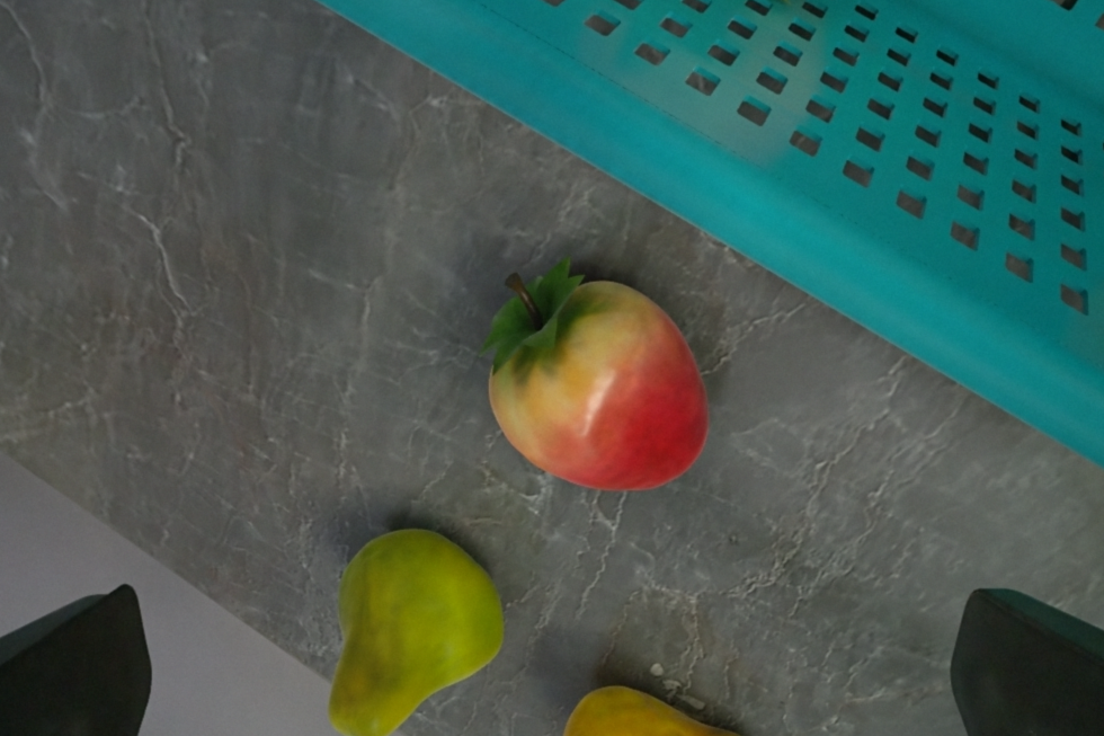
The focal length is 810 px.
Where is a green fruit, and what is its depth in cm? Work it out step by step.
Location: (428, 635)
Edges: (335, 670), (479, 565)
Apparent size = √((479 − 335)² + (670 − 565)²) = 178 px
Physical size ≈ 7.0 cm
Depth = focal length × physical size / apparent size = 810 × 7.0 / 178 = 31.9 cm
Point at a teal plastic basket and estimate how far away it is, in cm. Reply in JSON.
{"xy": [991, 357], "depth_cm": 12.9}
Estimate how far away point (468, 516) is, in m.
0.350
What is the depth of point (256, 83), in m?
0.285
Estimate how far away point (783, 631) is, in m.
0.315
